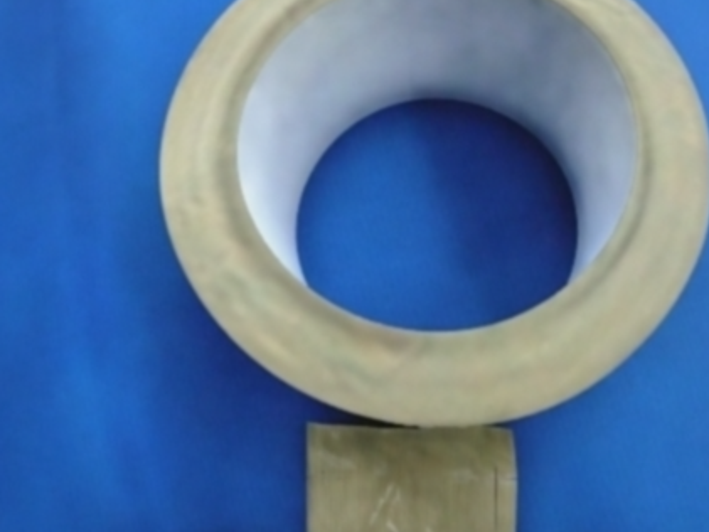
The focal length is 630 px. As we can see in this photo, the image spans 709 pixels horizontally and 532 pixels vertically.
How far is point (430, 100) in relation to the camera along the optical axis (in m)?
0.175

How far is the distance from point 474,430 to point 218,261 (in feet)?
0.230

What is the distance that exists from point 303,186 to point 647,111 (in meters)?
0.094

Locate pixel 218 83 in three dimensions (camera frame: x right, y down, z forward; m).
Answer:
(-0.028, -0.036, 0.122)

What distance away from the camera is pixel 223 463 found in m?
0.153

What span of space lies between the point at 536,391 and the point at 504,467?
5.0 centimetres

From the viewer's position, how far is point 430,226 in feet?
0.539

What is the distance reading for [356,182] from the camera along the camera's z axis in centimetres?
17.0

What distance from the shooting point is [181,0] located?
0.197 m

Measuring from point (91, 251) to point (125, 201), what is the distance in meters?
0.018

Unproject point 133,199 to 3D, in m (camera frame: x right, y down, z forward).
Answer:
(-0.065, -0.019, 0.177)

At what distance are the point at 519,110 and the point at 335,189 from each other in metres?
0.055

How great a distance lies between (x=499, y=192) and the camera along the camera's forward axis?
165mm

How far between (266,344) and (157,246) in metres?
0.080

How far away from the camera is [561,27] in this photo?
124mm

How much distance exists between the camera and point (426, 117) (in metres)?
0.173

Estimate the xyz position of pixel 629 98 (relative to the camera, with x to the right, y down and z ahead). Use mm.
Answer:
(53, -32, 111)

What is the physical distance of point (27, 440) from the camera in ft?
0.528
